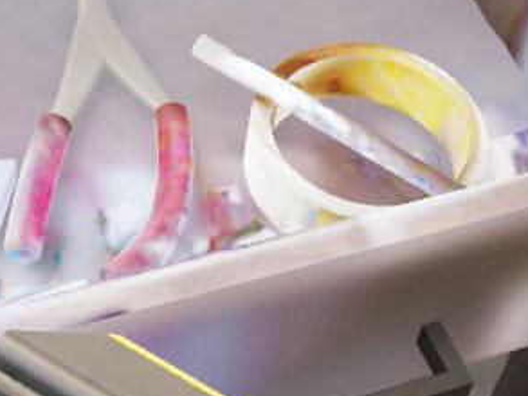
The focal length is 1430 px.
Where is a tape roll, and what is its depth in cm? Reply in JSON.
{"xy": [429, 105], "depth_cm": 51.3}
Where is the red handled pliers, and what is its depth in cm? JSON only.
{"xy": [123, 62], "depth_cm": 51.1}
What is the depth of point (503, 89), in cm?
53.9
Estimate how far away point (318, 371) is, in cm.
44.0
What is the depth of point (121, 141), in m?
0.498
